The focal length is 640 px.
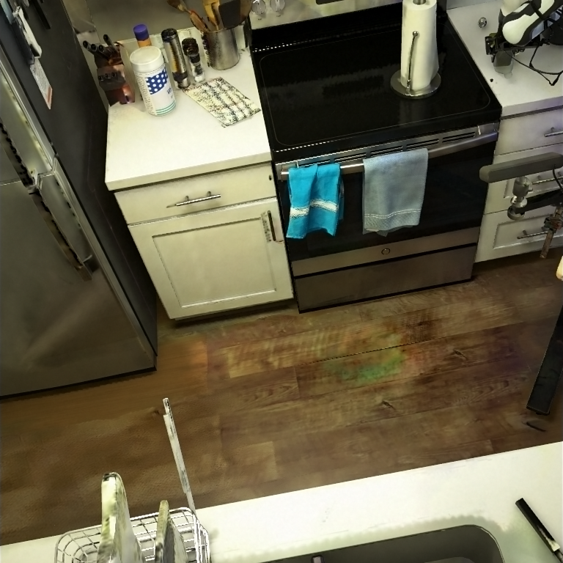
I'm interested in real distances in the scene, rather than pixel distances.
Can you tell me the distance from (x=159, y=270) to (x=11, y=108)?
944 millimetres

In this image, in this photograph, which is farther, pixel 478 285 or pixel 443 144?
pixel 478 285

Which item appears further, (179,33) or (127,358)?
(127,358)

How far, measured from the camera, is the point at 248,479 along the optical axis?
7.660ft

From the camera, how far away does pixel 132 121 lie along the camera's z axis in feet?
7.357

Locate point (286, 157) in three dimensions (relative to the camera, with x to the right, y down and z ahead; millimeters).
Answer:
(15, -403, 2073)

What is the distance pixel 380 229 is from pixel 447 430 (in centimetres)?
78.8

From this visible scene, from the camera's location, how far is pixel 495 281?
275.3 cm

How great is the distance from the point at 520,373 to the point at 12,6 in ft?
6.889

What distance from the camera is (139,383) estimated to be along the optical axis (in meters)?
2.648

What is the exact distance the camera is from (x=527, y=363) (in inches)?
98.05

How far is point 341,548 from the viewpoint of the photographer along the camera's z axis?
1.279m

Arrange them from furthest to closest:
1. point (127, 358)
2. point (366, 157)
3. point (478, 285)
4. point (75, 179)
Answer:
point (478, 285)
point (127, 358)
point (366, 157)
point (75, 179)

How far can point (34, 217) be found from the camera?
1.896 metres

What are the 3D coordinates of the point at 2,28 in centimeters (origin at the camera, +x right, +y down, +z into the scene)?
(-69.6, -63.0, 159.5)

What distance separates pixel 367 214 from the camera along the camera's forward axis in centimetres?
222.6

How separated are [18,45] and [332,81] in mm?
1042

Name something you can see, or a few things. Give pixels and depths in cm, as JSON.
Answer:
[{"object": "thin whitish rod", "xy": [171, 422], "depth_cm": 126.6}, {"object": "bright blue towel", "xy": [310, 200], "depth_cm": 217.0}, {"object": "cabinet door", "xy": [246, 270], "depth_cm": 251.4}, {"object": "light blue towel", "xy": [391, 196], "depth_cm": 216.7}, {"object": "paper towel holder", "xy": [425, 90], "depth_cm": 213.1}, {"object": "white patterned cloth", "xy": [234, 111], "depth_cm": 219.9}]
